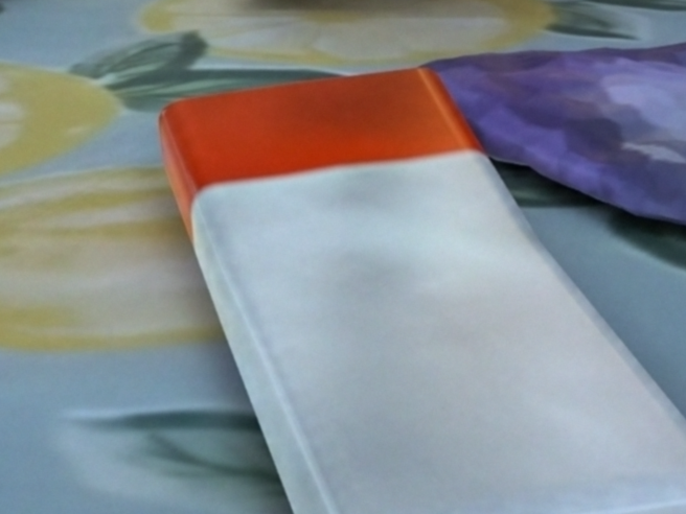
> between the surface at (x=546, y=350) and the surface at (x=640, y=302) which is further from camera
The surface at (x=640, y=302)
> Find the distance between the white orange block located at (x=345, y=289) and the surface at (x=526, y=344).
2.4 centimetres
> how far between the surface at (x=224, y=318) and the surface at (x=46, y=20)
17.8 centimetres
> The surface at (x=20, y=339) — depth?
21.0 centimetres
> Compute the depth difference, the surface at (x=46, y=20) minus the surface at (x=526, y=344).
18.7 centimetres
> I need to know which of the surface at (x=104, y=125) and the white orange block located at (x=345, y=289) is farther from the camera.
The surface at (x=104, y=125)
> How far off is the surface at (x=20, y=339) from the surface at (x=546, y=350)?
6.8 centimetres
> If I'm looking through this camera, how far away is the surface at (x=224, y=318)?
19.7 centimetres
